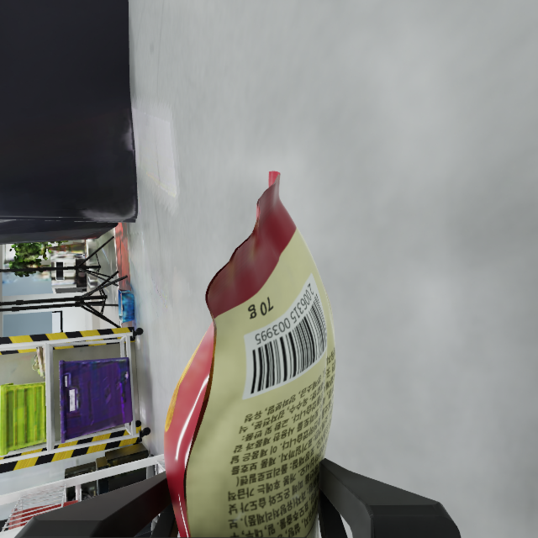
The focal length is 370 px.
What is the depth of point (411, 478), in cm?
39.5
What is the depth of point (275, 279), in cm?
10.8
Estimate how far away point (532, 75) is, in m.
0.278
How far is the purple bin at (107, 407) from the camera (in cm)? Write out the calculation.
Real span ≈ 32.5 cm
Opposite edges: (93, 359), (97, 431)
Apparent span = sqrt((97 - 93)^2 + (431 - 359)^2) = 72 px
Depth = focal length * real span / apparent span = 370 * 32.5 / 72 = 167.0 cm
